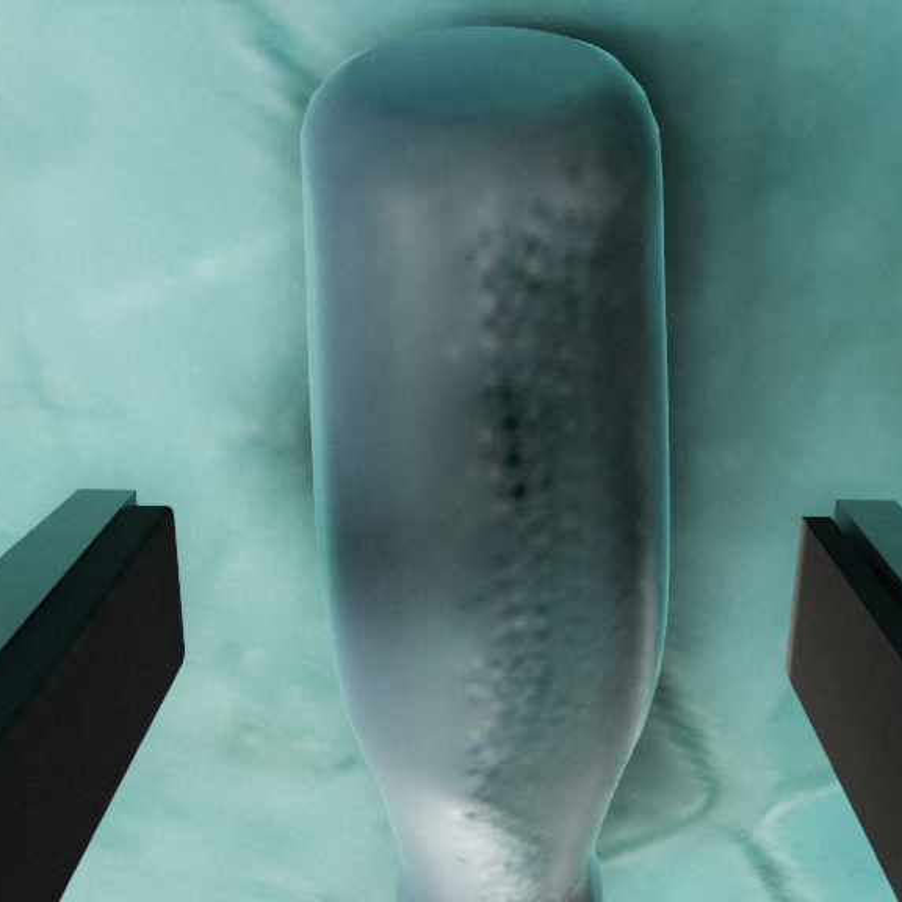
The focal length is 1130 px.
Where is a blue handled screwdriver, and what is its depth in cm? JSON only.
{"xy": [470, 196], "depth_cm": 5.7}
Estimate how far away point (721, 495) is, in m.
0.098
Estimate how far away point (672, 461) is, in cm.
9.6
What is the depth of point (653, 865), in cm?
12.9
